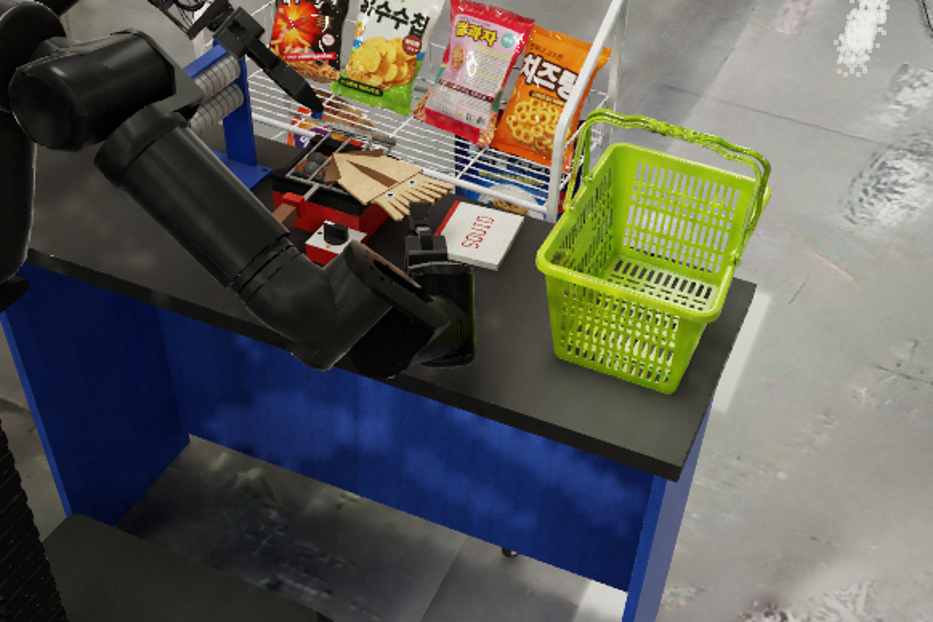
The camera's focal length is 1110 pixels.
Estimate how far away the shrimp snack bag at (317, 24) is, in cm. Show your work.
True span ≈ 13.0 cm
Opposite edges: (274, 17), (342, 29)
Span in the image = √((342 - 274)² + (29 - 17)²) = 69 px
Distance from the camera = focal length × true span / span in the image = 1110 × 13.0 / 69 = 209.1 cm
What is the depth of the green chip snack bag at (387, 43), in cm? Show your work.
True span ≈ 13.4 cm
Opposite edges: (354, 33), (424, 55)
Span in the image = √((424 - 354)² + (55 - 33)²) = 73 px
Distance from the camera = focal length × true span / span in the image = 1110 × 13.4 / 73 = 203.8 cm
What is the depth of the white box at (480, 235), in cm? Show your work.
True span ≈ 12.0 cm
Opposite edges: (439, 226), (511, 243)
Span in the image = √((511 - 439)² + (243 - 226)²) = 74 px
Distance from the camera = focal length × true span / span in the image = 1110 × 12.0 / 74 = 180.0 cm
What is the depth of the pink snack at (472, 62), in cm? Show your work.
True span ≈ 22.9 cm
Opposite edges: (448, 131), (493, 6)
Span in the image = √((493 - 448)² + (131 - 6)²) = 133 px
Distance from the camera = focal length × true span / span in the image = 1110 × 22.9 / 133 = 191.1 cm
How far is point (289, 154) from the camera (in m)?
1.909
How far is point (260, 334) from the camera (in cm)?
160.0
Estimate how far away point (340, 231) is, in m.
1.676
